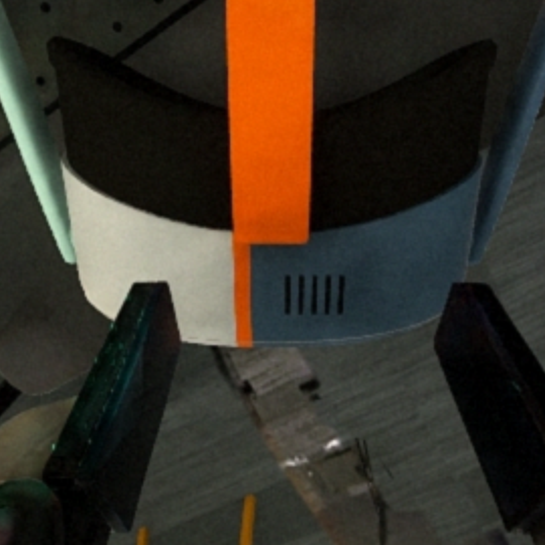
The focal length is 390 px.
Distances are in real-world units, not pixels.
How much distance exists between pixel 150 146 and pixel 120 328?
0.079 metres

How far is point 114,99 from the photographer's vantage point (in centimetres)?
12.3

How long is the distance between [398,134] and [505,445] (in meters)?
0.096

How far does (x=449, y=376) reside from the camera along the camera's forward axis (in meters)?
0.086

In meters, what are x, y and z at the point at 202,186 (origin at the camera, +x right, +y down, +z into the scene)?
(-0.024, -0.032, 0.134)

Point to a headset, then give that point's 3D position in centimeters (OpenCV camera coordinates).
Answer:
(267, 249), at (-0.1, -1.1, 14.0)

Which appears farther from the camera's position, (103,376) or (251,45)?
(251,45)

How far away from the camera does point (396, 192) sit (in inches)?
5.28

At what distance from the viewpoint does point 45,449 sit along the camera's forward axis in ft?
0.199

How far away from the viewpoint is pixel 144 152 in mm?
131

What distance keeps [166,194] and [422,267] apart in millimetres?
99

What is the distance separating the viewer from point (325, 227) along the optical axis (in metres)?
0.138

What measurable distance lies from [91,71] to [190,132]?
3.9 centimetres

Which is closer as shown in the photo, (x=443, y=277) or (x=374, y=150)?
(x=374, y=150)

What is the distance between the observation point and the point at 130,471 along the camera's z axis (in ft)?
0.223

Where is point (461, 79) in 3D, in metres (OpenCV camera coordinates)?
(0.064, -0.066, 0.121)

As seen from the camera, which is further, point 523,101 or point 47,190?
point 47,190

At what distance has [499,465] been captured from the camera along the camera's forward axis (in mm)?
69
